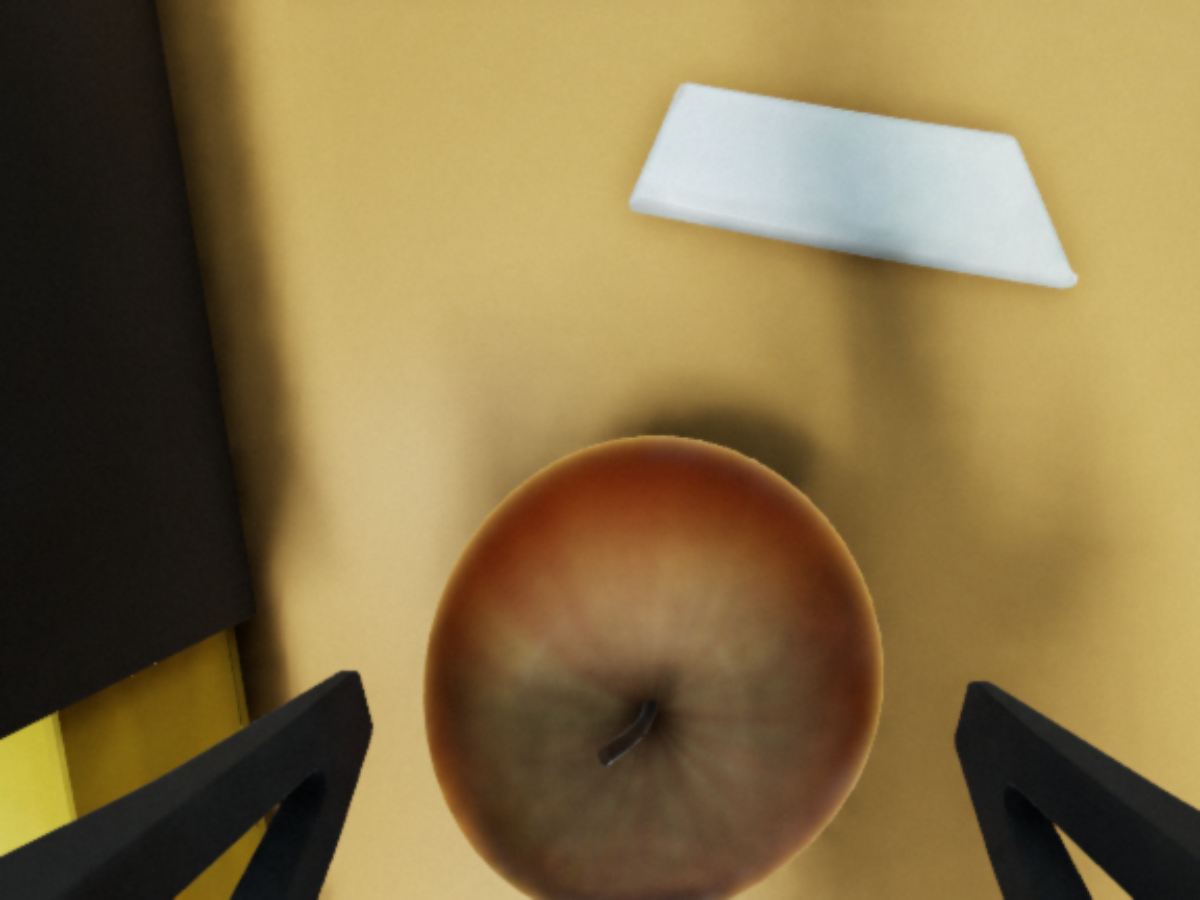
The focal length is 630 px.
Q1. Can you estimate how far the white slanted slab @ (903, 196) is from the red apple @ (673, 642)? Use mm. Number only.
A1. 112

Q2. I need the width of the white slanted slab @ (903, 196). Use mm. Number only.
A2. 30

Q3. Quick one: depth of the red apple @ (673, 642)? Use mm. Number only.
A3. 89

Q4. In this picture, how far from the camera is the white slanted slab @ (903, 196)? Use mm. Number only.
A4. 141

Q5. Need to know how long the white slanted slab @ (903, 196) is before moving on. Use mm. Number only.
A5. 89

